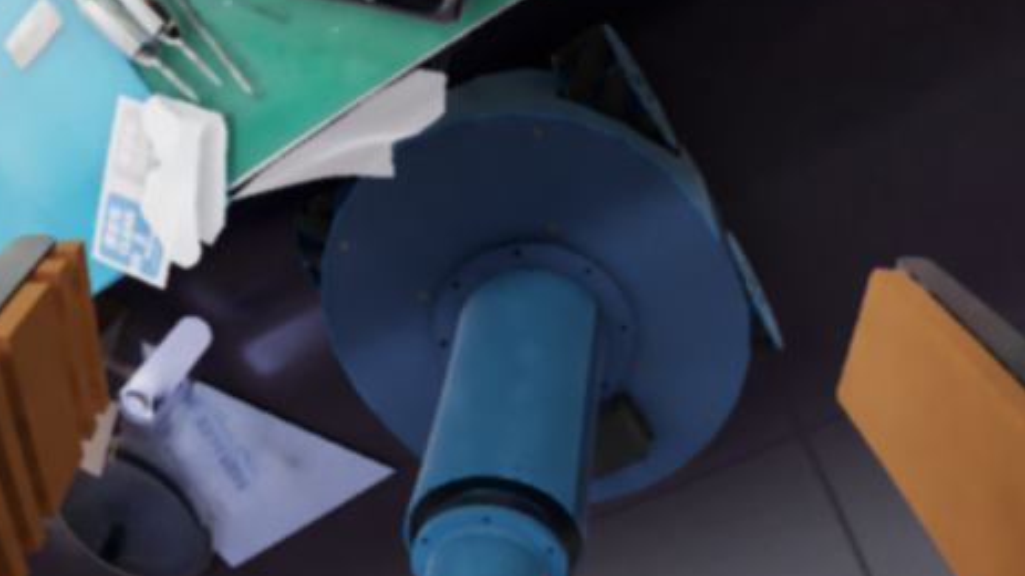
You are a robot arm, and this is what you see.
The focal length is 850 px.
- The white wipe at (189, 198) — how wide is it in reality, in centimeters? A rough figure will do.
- 4 cm
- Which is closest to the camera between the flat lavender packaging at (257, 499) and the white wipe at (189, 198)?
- the white wipe
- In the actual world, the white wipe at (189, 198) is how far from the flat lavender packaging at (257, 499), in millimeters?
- 1376 mm
